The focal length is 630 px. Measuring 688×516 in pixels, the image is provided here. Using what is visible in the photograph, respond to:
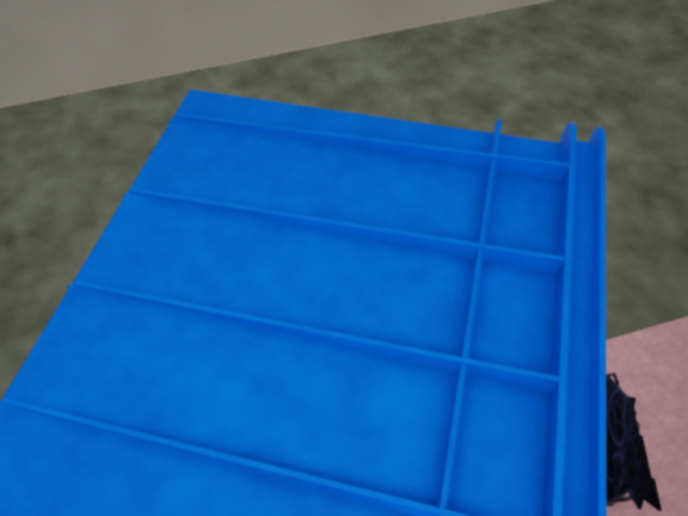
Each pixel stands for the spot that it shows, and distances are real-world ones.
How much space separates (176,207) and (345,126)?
148mm

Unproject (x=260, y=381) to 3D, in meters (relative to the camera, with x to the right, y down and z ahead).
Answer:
(-0.048, 0.072, 0.364)

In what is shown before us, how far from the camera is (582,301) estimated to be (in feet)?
1.30

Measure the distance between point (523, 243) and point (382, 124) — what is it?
0.15 meters

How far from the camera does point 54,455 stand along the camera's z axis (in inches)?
13.24

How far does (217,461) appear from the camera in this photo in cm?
33.5

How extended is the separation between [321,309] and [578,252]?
17.2cm

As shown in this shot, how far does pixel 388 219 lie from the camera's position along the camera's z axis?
17.31 inches

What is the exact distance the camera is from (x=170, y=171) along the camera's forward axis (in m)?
0.47

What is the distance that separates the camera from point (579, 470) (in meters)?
0.33

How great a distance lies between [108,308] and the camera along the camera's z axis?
0.39 meters

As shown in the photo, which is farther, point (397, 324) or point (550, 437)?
point (397, 324)

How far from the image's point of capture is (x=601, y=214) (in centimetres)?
42.2

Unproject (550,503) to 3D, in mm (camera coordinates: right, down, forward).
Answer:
(101, 120, 315)

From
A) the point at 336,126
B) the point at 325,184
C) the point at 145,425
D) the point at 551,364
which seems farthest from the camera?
the point at 336,126

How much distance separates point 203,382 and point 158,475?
0.06 metres

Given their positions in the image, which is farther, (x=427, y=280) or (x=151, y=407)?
(x=427, y=280)

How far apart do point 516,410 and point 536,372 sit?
0.03 meters

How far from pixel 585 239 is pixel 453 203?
9.0 centimetres

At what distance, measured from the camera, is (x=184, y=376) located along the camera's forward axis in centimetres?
36.6

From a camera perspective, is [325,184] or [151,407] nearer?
[151,407]

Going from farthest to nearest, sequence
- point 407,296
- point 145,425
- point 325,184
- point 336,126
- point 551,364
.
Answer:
point 336,126 → point 325,184 → point 407,296 → point 551,364 → point 145,425

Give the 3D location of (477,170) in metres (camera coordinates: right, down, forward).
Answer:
(0.098, -0.064, 0.469)
